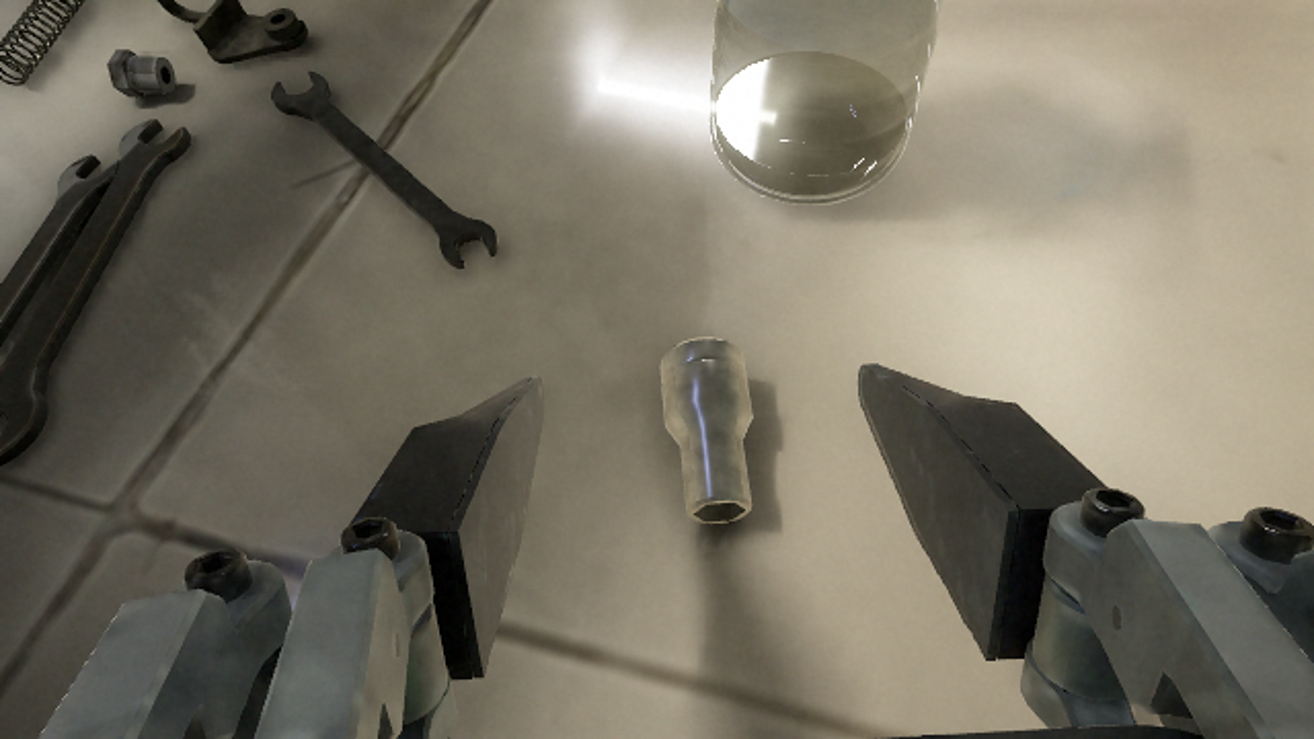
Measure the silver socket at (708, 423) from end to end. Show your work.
Physical size ≈ 4.4 cm
Edges: (697, 338), (723, 523)
Apparent size = √((723 − 697)² + (523 − 338)²) = 187 px
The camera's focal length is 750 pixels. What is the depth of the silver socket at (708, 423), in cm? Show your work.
Depth = focal length × physical size / apparent size = 750 × 4.4 / 187 = 17.6 cm
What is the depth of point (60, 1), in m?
0.306
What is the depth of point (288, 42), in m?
0.282
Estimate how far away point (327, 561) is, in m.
0.061
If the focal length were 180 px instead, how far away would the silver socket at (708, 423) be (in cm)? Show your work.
Depth = focal length × physical size / apparent size = 180 × 4.4 / 187 = 4.2 cm
